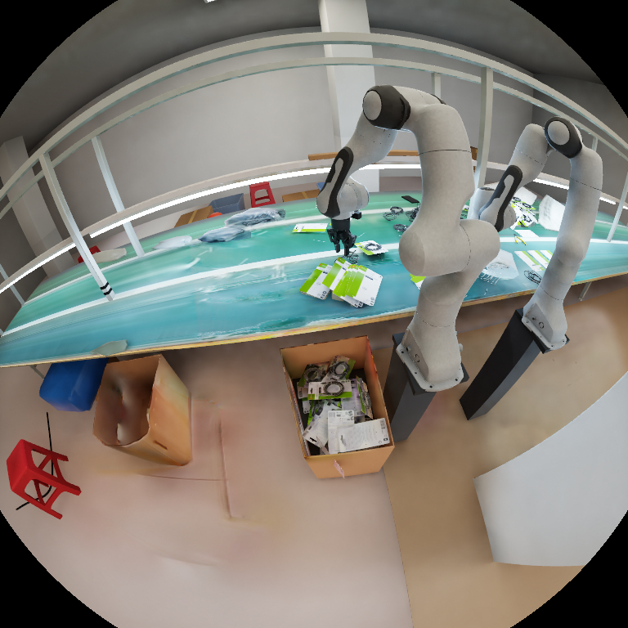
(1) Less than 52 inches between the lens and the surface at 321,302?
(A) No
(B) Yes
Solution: (B)
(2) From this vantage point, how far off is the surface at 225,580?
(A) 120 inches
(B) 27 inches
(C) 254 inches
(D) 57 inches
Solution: (B)
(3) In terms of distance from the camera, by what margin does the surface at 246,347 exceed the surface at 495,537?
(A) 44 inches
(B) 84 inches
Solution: (A)
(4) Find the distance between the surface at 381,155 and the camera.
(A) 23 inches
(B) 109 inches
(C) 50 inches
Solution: (A)
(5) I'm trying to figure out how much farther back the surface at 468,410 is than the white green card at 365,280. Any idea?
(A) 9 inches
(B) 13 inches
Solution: (A)
